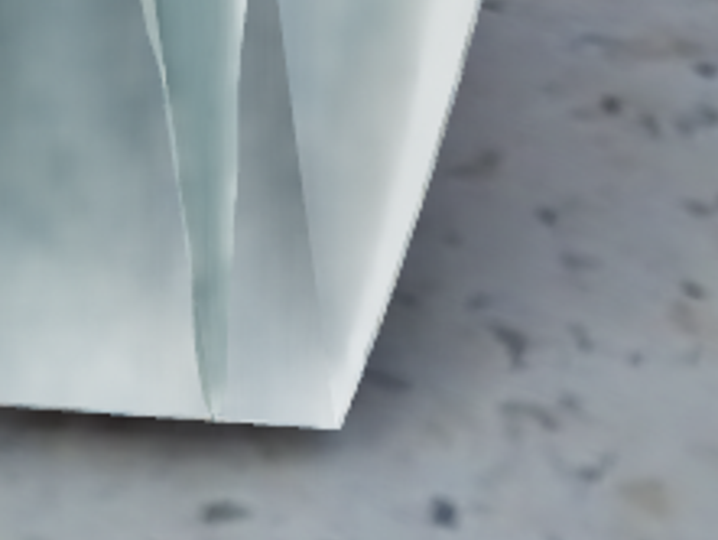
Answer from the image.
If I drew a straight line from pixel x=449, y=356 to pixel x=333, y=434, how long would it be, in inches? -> I get 0.5 in.
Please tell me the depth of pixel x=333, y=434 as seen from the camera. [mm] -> Around 160 mm.
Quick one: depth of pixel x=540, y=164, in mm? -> Depth: 183 mm.
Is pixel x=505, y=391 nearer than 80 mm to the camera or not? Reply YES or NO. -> NO
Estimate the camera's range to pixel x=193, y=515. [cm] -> Depth: 15.2 cm.
